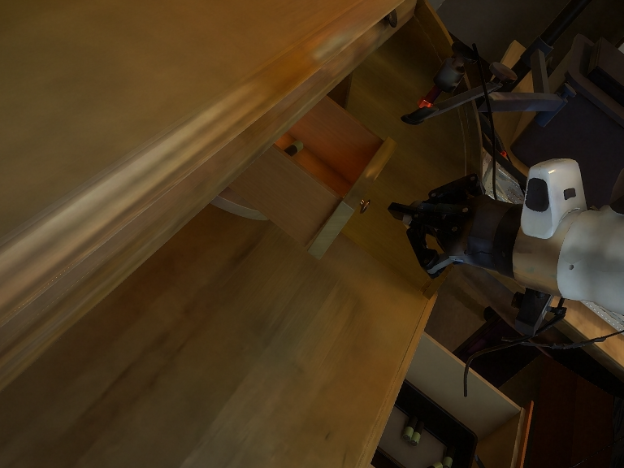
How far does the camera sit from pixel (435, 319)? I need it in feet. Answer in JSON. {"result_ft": 8.4}
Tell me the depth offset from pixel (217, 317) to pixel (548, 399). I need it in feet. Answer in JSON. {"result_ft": 4.9}
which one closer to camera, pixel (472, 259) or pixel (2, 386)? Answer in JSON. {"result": "pixel (2, 386)"}
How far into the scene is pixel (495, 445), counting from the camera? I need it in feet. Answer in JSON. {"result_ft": 4.1}
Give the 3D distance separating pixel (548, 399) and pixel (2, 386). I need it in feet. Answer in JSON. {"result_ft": 7.7}
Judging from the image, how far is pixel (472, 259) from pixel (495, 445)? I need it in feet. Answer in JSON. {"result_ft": 1.9}
